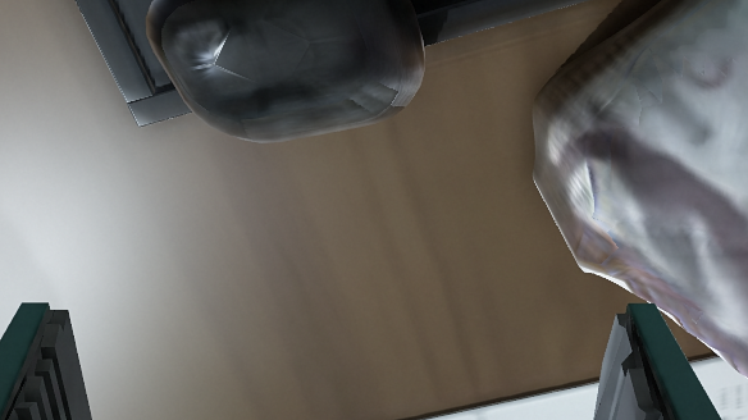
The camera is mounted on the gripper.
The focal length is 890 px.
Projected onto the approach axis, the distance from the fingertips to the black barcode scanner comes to 2.7 inches.
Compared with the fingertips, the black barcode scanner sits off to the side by 0.9 inches to the left.
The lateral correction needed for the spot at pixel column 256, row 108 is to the left.
